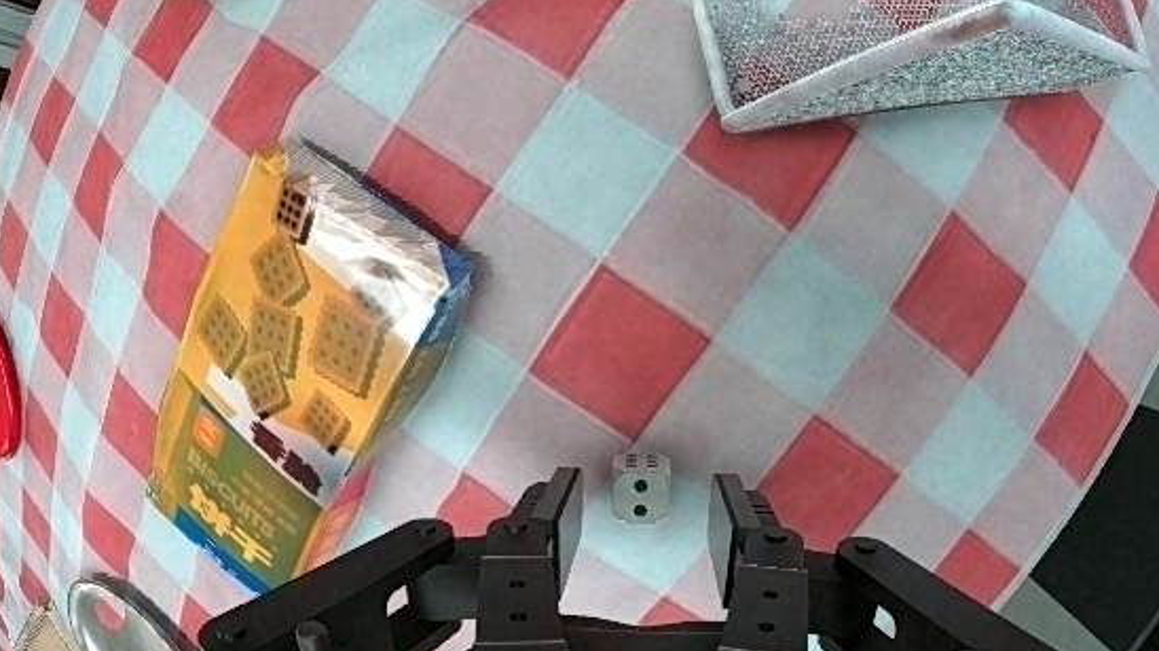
distance from camera to the snack package near column 256, row 408, in mm? Answer in JSON.
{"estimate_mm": 154}
Looking at the small white die near column 648, row 495, how wide is it, in mm? Answer in JSON.
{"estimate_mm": 17}
Would you say the wire mesh holder near column 800, row 98 or the small white die near column 648, row 495 is farther from the camera? Answer in JSON.
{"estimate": "small white die"}
In the actual world, the snack package near column 256, row 408 is how far from the small white die near column 648, row 495, in mm? Answer in JSON.
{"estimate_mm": 128}
